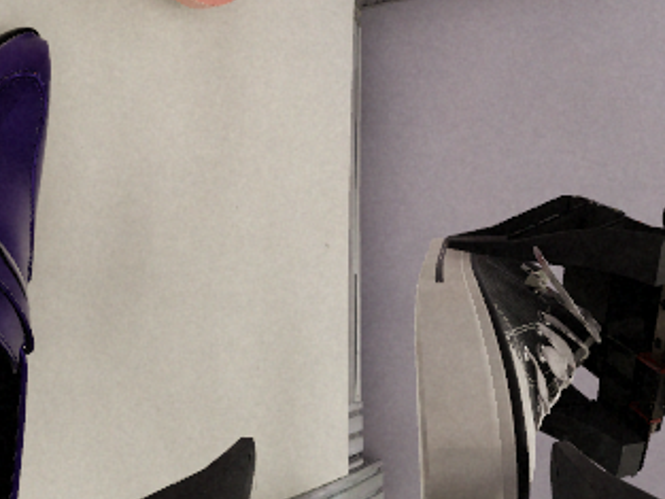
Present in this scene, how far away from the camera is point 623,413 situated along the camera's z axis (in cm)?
27.9

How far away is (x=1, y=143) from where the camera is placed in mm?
267

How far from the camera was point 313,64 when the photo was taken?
714 mm

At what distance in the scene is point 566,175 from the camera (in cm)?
78.0

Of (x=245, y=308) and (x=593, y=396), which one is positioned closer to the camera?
(x=245, y=308)

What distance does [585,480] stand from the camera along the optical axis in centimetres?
13.8

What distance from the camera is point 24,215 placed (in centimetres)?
28.3

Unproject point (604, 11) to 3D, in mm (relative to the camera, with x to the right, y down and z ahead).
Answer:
(405, -348, 781)

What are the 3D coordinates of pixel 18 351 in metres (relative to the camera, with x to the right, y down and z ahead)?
(-0.147, 0.052, 0.255)

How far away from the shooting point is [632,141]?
0.74m

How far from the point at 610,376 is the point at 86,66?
15.30 inches

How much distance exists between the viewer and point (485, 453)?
0.562ft

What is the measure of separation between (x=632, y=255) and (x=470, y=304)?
8.8cm

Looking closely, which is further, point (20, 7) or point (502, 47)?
point (502, 47)

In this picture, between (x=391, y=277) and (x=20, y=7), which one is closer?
(x=20, y=7)

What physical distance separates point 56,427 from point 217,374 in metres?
0.18

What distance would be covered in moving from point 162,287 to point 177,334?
1.60 inches

